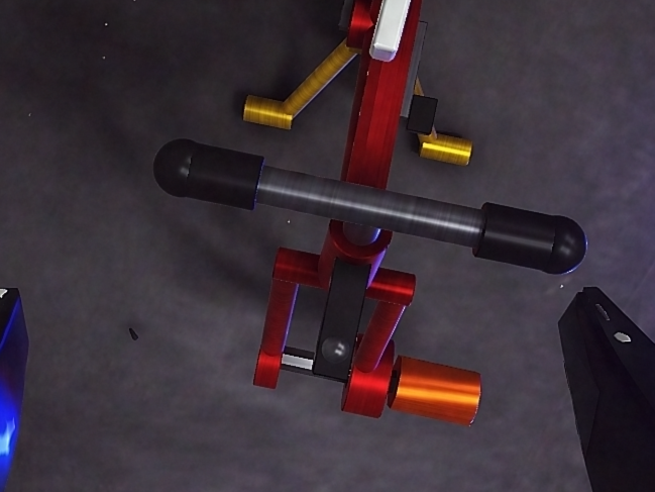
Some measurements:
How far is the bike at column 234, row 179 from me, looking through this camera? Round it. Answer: roughly 19 cm
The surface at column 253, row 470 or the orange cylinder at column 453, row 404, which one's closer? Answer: the orange cylinder at column 453, row 404
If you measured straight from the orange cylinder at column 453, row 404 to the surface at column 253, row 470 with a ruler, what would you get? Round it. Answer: roughly 8 cm
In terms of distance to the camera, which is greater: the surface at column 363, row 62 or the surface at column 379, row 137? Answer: the surface at column 363, row 62
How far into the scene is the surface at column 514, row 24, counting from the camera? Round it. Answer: roughly 34 cm
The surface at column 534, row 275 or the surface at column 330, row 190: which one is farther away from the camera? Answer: the surface at column 534, row 275
